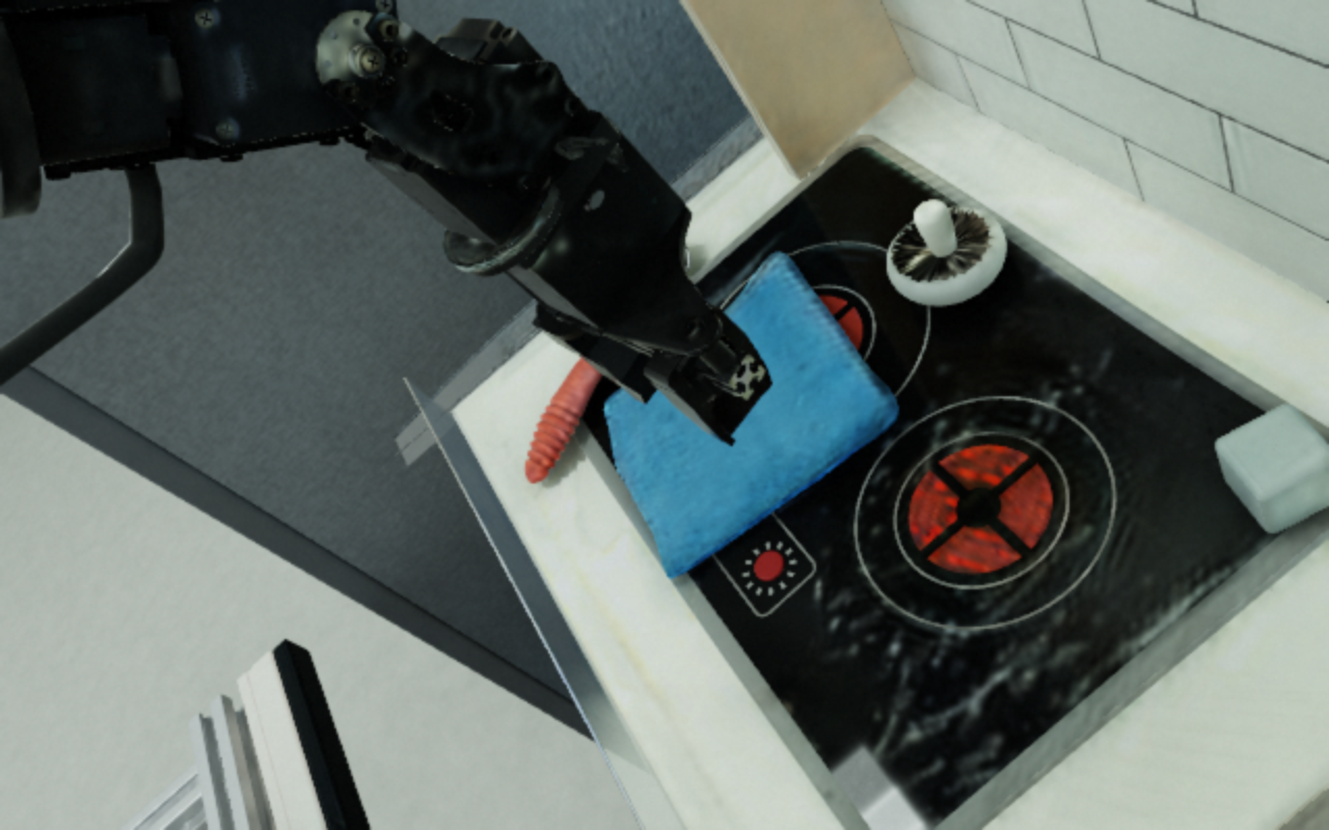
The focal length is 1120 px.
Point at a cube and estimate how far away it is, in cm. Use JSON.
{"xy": [1271, 474], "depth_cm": 32.0}
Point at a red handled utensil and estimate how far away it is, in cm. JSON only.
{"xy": [557, 424], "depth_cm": 50.3}
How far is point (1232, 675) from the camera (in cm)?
32.4
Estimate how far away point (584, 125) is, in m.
0.298
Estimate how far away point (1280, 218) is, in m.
0.357
